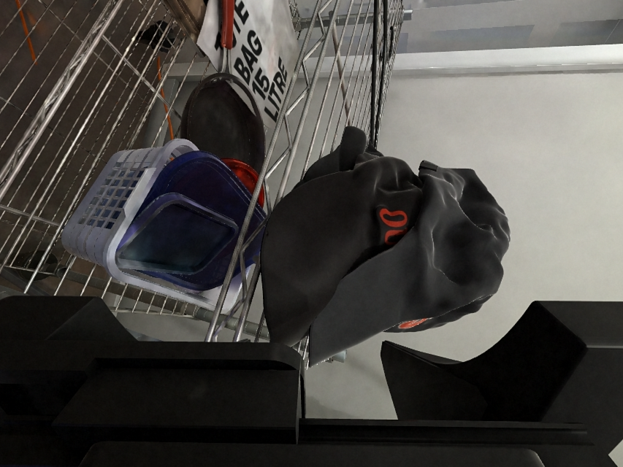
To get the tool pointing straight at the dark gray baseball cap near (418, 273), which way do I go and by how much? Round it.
Right by 0.08 meters, up by 0.00 meters
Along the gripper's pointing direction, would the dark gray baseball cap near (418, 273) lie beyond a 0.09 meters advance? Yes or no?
No
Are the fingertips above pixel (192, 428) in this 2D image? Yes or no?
Yes
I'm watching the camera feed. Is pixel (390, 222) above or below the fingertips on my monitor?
Above
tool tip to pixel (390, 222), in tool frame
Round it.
Right by 0.06 meters, up by 0.03 meters, forward by 0.09 meters
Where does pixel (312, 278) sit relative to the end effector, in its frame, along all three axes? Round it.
Left by 0.00 meters, up by 0.01 meters, forward by 0.04 meters
